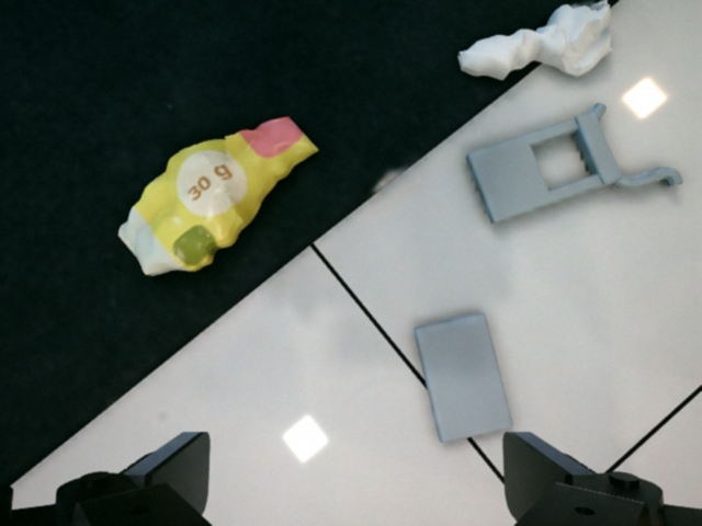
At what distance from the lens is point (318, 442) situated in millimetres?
273

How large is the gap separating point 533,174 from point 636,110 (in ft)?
0.31

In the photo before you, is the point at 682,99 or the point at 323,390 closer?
the point at 323,390

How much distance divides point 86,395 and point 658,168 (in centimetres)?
39.9

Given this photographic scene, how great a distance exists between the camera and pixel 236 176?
26.8 cm

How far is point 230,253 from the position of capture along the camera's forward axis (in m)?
0.28

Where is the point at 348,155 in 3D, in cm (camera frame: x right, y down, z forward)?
(-0.2, -7.3, 29.2)

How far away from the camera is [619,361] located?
280 millimetres

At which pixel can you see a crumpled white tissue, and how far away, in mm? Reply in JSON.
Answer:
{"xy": [556, 46], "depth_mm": 283}

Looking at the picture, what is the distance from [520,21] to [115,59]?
285mm

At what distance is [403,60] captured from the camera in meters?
0.30

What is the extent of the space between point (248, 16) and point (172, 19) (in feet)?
0.17

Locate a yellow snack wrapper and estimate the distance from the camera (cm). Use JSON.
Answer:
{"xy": [234, 179], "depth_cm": 26.8}

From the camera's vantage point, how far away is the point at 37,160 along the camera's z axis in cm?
29.0

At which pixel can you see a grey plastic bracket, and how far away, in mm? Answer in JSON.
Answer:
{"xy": [512, 173], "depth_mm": 282}

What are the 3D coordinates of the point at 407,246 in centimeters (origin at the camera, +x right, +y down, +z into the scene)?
(3.8, -1.1, 28.8)

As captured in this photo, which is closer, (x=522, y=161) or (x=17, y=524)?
(x=17, y=524)

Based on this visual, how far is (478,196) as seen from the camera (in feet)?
0.96

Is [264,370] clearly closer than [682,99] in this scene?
Yes

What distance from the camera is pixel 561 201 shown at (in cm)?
29.2
